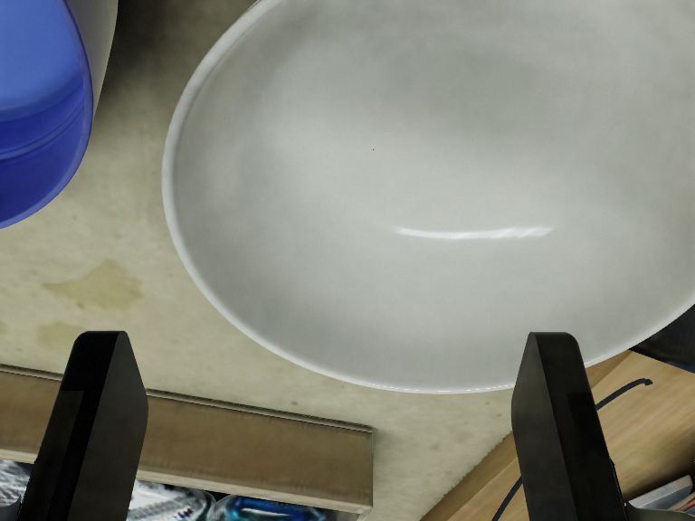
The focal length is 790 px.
In camera coordinates, the spot at [442, 421] has a depth of 343 millimetres.
The actual distance between the spot at [268, 56] and the spot at [261, 124] is close to 23 millimetres.
Of the spot at [516, 240] and the spot at [646, 69], the one sitting further away is the spot at [516, 240].
The spot at [459, 195] has a depth from the camera of 243 millimetres.
The estimated depth of the spot at [261, 124] from the camera is 215 millimetres.
In camera coordinates, the spot at [125, 146] has a depth of 241 millimetres.
The camera's distance to the spot at [268, 56] comes out to 197 millimetres.
